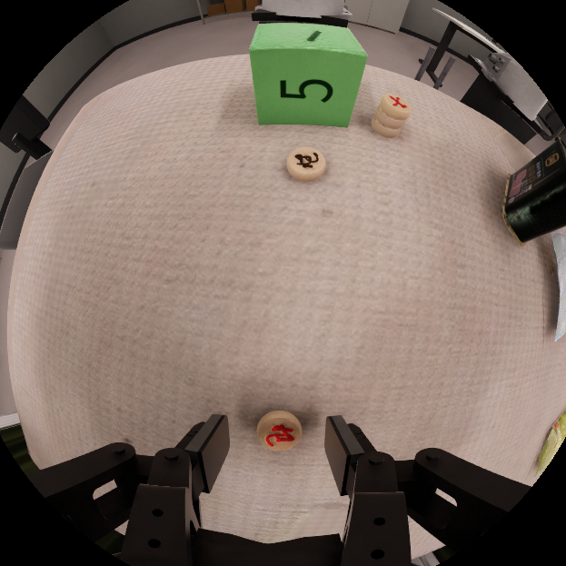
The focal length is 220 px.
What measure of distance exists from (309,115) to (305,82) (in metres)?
0.031

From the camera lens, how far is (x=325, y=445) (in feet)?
0.288

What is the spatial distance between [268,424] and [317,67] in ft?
0.674

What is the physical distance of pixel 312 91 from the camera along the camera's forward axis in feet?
0.349

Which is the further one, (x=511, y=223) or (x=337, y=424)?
(x=511, y=223)

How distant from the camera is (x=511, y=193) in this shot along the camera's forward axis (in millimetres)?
120

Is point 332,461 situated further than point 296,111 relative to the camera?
No

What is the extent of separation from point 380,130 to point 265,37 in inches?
4.25

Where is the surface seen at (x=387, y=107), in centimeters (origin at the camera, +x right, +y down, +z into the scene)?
(7.4, -12.5, 11.1)

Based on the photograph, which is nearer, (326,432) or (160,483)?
(160,483)

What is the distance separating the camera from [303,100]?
11.5 cm

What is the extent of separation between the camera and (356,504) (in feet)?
0.094

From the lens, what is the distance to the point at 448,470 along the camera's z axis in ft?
0.112

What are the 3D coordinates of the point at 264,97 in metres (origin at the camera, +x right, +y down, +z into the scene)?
(-0.012, -0.124, 0.112)

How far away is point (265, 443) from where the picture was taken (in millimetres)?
98

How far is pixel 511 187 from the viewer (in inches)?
4.81

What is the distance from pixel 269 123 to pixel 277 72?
47 millimetres

